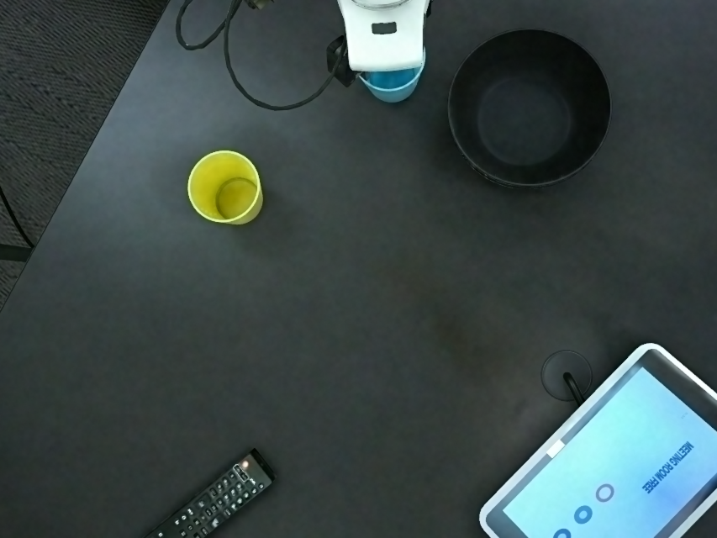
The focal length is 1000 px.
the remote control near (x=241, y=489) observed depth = 43 inches
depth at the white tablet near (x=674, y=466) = 39 inches
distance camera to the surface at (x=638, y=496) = 40 inches
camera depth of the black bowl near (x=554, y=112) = 44 inches
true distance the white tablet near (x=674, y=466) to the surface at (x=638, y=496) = 2 inches
